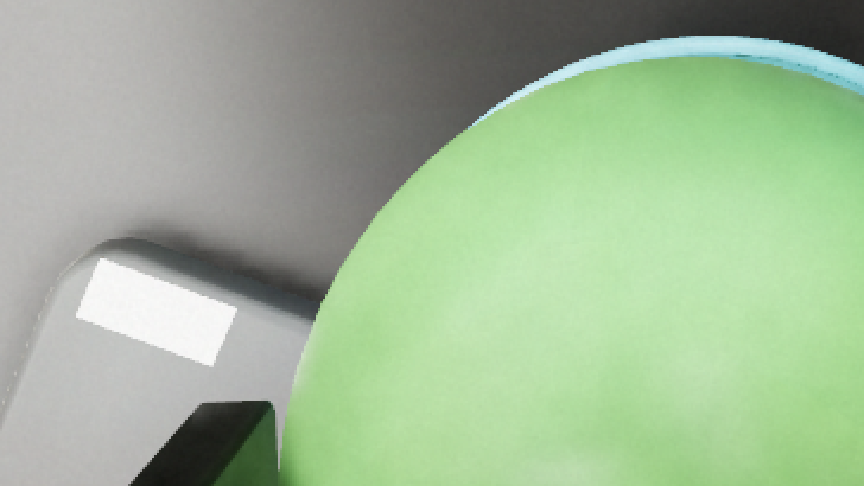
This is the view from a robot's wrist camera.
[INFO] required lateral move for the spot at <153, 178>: Left.
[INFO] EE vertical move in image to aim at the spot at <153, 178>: Up.
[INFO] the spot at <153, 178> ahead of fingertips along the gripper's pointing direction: 9.0 centimeters.
